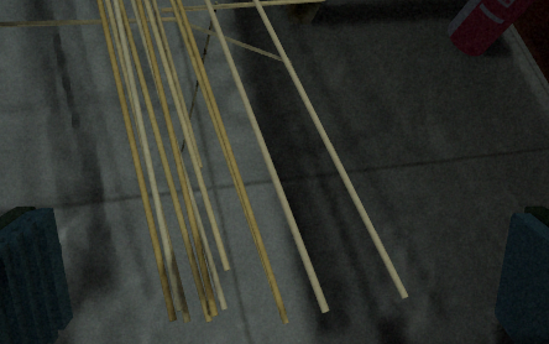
Is the gap between the camera and point (x=173, y=89) smaller than 6 inches?
No.
what depth is point (x=184, y=172) at
No need to be exact. Write numbers in words.
Nine inches.
What's the camera depth reading for point (x=61, y=24)? No need to be exact. Write numbers in words.
Nine inches.
Tell me the distance from the viewpoint to point (x=542, y=262). No need to be exact. Write numbers in words.
Three inches.
